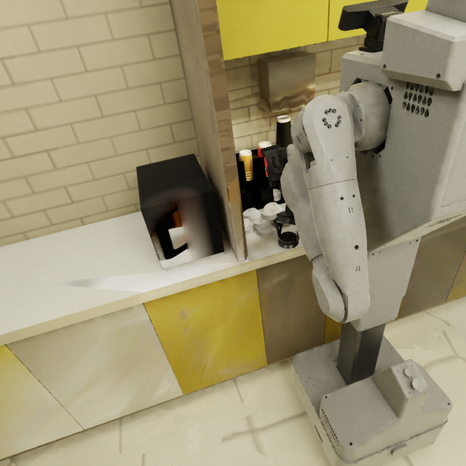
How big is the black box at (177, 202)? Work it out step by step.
Actual size ~ 45.2 cm
Edges: (165, 160), (194, 260)
Size in the image = sqrt((194 - 165)**2 + (260 - 160)**2) = 104 px
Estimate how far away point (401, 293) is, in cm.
110.9
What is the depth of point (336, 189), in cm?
70.9
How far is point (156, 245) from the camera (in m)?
1.192
